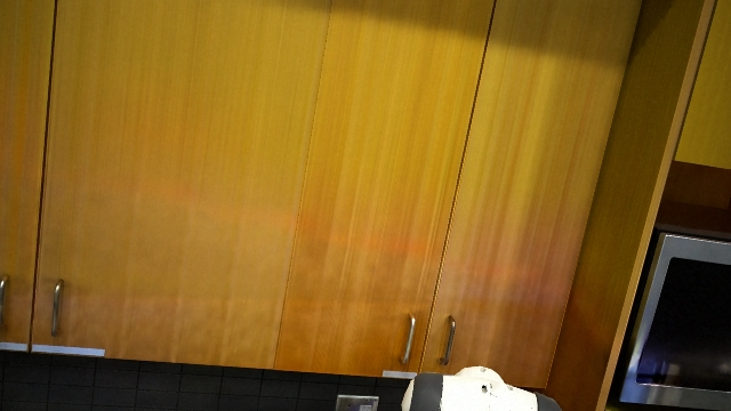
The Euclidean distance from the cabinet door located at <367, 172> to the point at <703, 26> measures 0.64 meters.
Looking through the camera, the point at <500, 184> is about 1.33 meters away.
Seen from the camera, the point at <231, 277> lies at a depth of 1.27 meters.
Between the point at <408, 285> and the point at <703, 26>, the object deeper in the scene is the point at <408, 285>.
